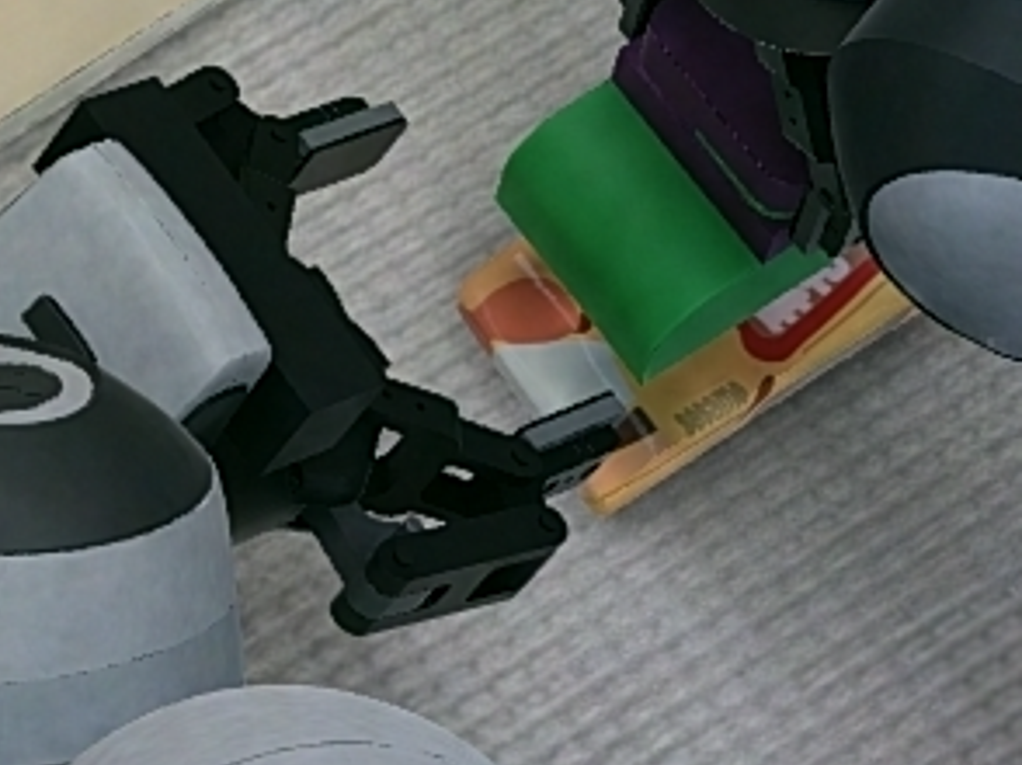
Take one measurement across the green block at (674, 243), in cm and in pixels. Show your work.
Physical size ≈ 7.1 cm
Edges: (566, 105), (737, 323)
Size in pixels = sqrt((737 - 566)^2 + (323 - 105)^2) = 277 px
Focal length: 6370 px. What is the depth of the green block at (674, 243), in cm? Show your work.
Depth = focal length * physical size / size in pixels = 6370 * 7.1 / 277 = 163.3 cm
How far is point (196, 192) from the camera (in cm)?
143.0
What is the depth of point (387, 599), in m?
1.48
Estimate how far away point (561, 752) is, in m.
1.67
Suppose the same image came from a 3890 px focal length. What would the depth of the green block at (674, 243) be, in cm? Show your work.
Depth = focal length * physical size / size in pixels = 3890 * 7.1 / 277 = 99.7 cm
